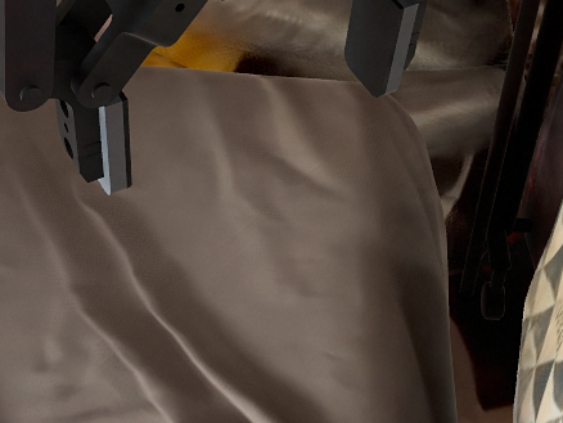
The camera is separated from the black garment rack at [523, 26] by 35.4 inches.
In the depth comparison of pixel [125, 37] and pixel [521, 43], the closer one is pixel [125, 37].
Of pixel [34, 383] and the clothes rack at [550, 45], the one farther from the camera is the clothes rack at [550, 45].
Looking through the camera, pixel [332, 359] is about 25.9 inches away.
